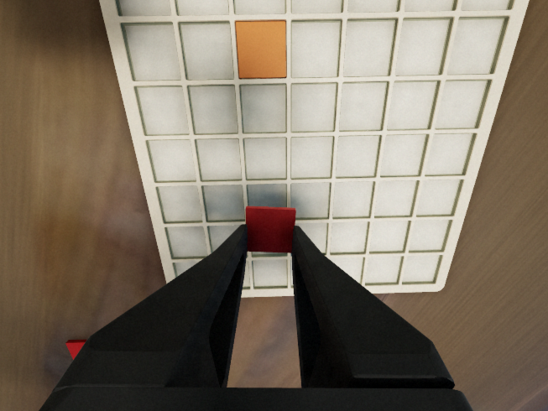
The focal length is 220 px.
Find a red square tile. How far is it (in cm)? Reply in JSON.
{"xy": [273, 221], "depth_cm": 11.2}
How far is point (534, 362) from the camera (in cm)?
21.5
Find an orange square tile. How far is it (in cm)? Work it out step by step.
Pixel: (253, 40)
Opposite edges: (237, 50), (286, 49)
Size in pixels = sqrt((286 - 237)^2 + (50 - 49)^2) = 49 px
Real size: about 2.6 cm
Depth = focal length * real size / size in pixels = 220 * 2.6 / 49 = 11.7 cm
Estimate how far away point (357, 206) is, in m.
0.150
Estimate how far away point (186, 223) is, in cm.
14.9
